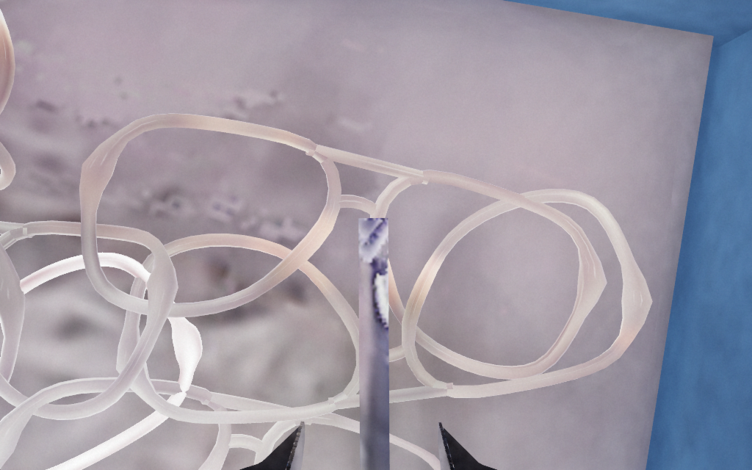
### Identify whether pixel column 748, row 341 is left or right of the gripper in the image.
right

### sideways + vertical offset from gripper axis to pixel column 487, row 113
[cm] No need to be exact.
right by 4 cm, up by 7 cm

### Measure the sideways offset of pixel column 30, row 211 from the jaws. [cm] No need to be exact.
left by 11 cm

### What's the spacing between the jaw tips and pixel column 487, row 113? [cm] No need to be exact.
12 cm

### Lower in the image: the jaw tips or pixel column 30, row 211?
the jaw tips

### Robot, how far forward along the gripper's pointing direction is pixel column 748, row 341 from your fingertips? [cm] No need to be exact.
5 cm

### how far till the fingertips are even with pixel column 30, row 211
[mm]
59 mm

